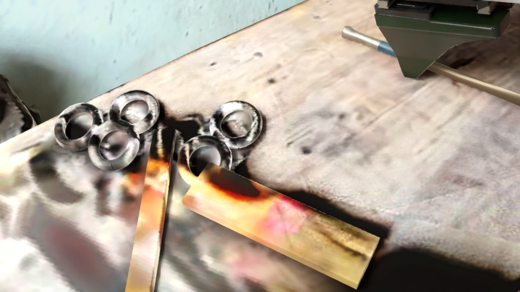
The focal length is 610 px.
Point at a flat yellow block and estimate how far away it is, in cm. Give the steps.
Position in the image: (333, 252)
Edge pixels: (194, 181), (368, 263)
Size in the image = sqrt((368 - 194)^2 + (263 - 181)^2) = 192 px
Physical size ≈ 14.1 cm
Depth = focal length * physical size / size in the image = 610 * 14.1 / 192 = 44.8 cm
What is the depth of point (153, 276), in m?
0.432
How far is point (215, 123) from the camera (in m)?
0.514
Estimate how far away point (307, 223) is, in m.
0.438
